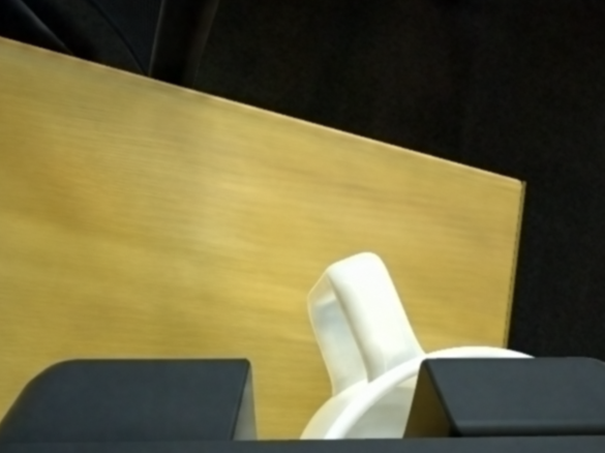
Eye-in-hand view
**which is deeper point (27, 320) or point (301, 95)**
point (301, 95)

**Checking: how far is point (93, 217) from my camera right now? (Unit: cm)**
26.3

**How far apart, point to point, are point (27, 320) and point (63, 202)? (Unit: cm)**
5.7

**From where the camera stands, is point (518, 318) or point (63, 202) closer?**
point (63, 202)

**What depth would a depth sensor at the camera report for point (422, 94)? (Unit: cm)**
114.6

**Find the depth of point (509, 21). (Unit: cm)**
122.3

